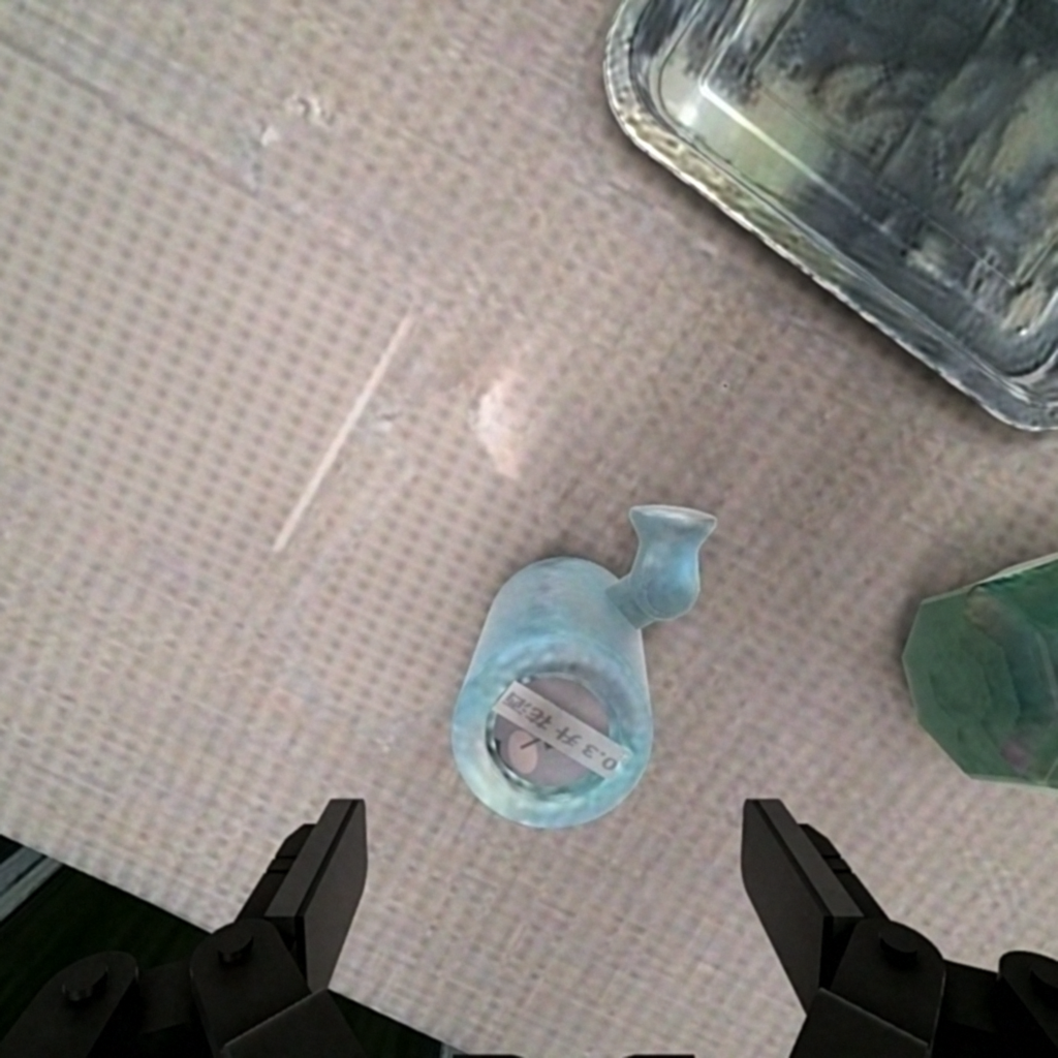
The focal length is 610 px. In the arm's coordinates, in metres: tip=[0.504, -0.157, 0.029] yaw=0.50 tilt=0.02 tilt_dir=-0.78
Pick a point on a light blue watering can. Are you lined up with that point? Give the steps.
Light blue watering can: at (548, 643)
Going straight down, the gripper lands at: (546, 727)
Offset right in the image ≈ 0.000 m
Offset up in the image ≈ 0.027 m
Image right, in the arm's axes = (cos(yaw), sin(yaw)) = (cos(0.50), sin(0.50)) = (0.878, 0.479)
Image up, in the arm's axes = (-sin(yaw), cos(yaw)) = (-0.479, 0.878)
Move = offset right · image right + offset up · image up = 0.000 · (0.878, 0.479) + 0.027 · (-0.479, 0.878) = (-0.013, 0.024) m
Goal = tip + move = (0.504, -0.157) + (-0.013, 0.024) = (0.491, -0.133) m
Distance to move = √((-0.013)² + 0.024²) = 0.027 m
Lined up (within 0.02 m)? 0.027 ≥ 0.02, so no
